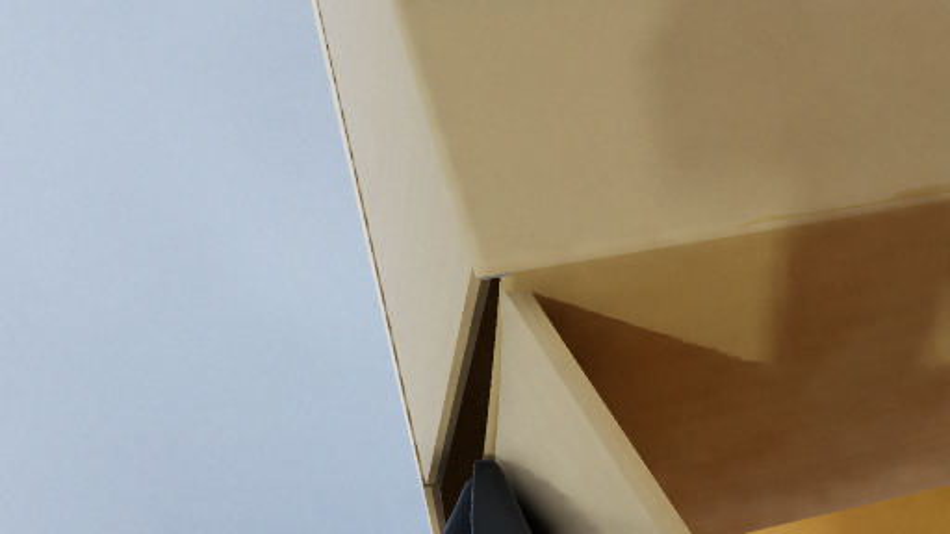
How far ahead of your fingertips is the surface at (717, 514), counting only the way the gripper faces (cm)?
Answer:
2.9 cm.
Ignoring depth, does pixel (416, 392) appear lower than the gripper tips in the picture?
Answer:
No.
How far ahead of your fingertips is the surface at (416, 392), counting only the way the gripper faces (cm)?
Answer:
1.2 cm.
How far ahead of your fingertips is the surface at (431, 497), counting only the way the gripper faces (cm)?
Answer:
0.7 cm.
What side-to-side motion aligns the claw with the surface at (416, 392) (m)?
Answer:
0.010 m left.
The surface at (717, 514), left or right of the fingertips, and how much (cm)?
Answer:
4.5 cm right.
